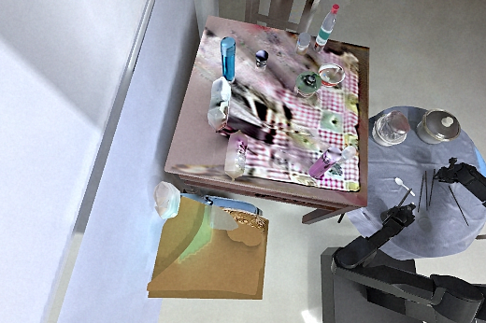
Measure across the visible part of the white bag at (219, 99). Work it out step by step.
True size ≈ 26.6 cm
Opposite edges: (215, 130), (223, 76)
Apparent size = √((223 - 215)² + (130 - 76)²) = 55 px
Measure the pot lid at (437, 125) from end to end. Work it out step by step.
True size ≈ 18.3 cm
Opposite edges: (426, 125), (457, 125)
Apparent size = 457 - 426 = 31 px
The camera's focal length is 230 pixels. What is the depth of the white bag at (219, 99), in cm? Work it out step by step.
Distance from the camera = focal length · true size / apparent size = 230 · 26.6 / 55 = 111.2 cm
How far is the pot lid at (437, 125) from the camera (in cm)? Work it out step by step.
Distance from the camera = focal length · true size / apparent size = 230 · 18.3 / 31 = 135.8 cm
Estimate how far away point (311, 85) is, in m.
1.155
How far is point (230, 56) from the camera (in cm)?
104.1
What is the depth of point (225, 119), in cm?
107.5
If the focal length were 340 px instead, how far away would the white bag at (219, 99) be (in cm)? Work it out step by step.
Distance from the camera = focal length · true size / apparent size = 340 · 26.6 / 55 = 164.4 cm
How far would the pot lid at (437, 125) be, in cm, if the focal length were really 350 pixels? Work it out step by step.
Distance from the camera = focal length · true size / apparent size = 350 · 18.3 / 31 = 206.6 cm
